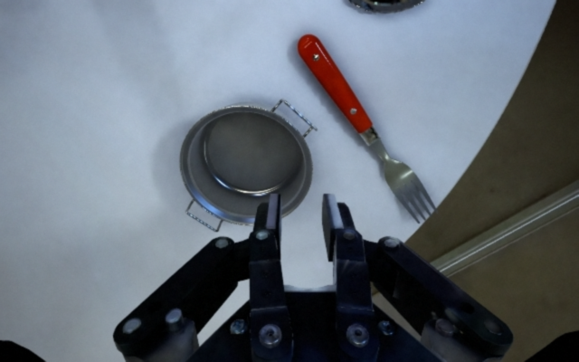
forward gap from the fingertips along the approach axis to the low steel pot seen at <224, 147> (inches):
4
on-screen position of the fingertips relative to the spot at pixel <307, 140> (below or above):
below
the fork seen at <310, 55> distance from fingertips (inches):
4
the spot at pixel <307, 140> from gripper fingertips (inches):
4
